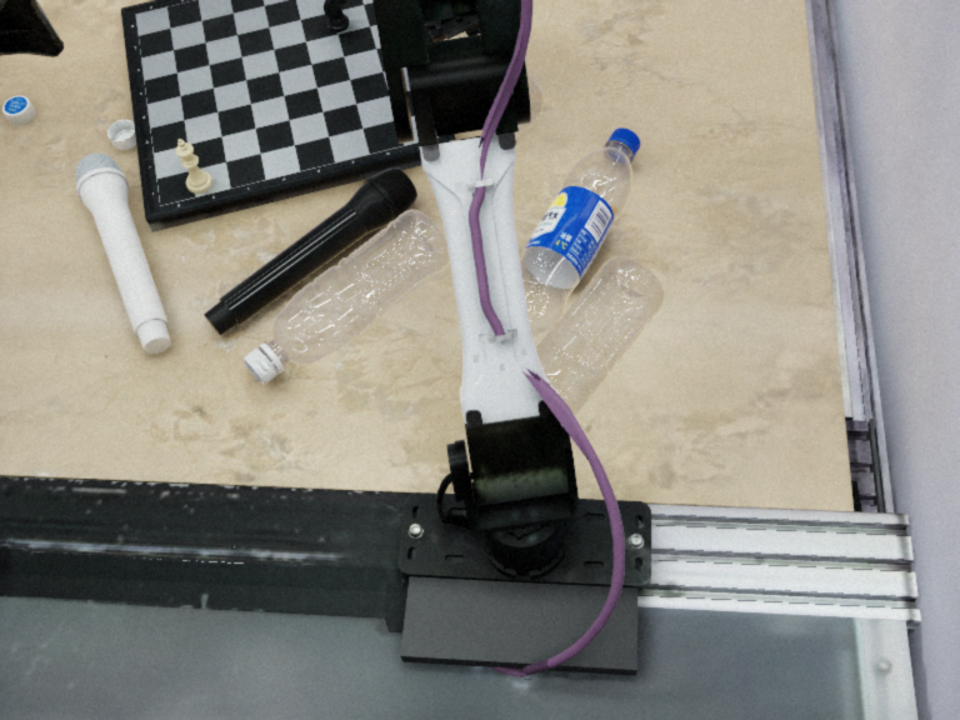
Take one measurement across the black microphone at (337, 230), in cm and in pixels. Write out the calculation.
Actual span ≈ 23.1 cm
Opposite edges: (210, 324), (408, 178)
Span in pixels = sqrt((408 - 210)^2 + (324 - 178)^2) = 246 px
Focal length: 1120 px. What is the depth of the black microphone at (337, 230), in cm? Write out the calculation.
Distance from the camera = focal length * actual span / span in pixels = 1120 * 23.1 / 246 = 105.2 cm
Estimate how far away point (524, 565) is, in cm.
85.5
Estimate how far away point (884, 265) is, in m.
1.00
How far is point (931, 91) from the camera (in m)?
0.86
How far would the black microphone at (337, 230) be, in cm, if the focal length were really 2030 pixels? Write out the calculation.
Distance from the camera = focal length * actual span / span in pixels = 2030 * 23.1 / 246 = 190.6 cm
